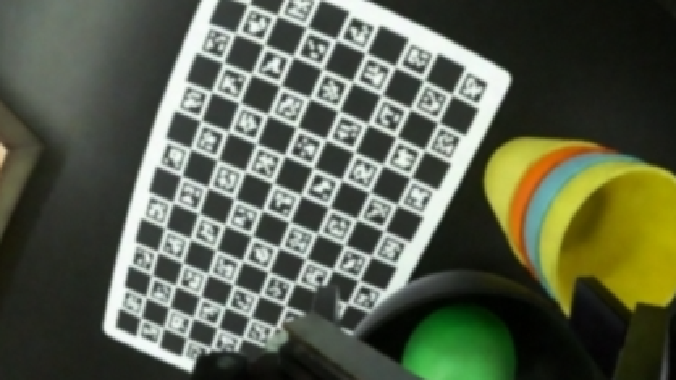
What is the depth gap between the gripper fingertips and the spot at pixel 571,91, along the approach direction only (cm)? 14.9 cm
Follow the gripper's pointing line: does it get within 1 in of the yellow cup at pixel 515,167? nope
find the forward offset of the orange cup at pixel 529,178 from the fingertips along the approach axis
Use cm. 5.9 cm
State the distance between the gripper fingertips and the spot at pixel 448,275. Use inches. 3.5 in
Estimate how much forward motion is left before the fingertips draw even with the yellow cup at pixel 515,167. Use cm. 8.4 cm
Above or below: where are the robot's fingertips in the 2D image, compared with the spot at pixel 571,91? below
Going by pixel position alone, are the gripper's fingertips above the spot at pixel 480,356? yep
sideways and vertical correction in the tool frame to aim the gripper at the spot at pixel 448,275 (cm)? 1.5 cm right, 3.0 cm down
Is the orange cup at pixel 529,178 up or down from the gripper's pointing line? up
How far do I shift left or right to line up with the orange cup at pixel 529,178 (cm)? 4.8 cm right
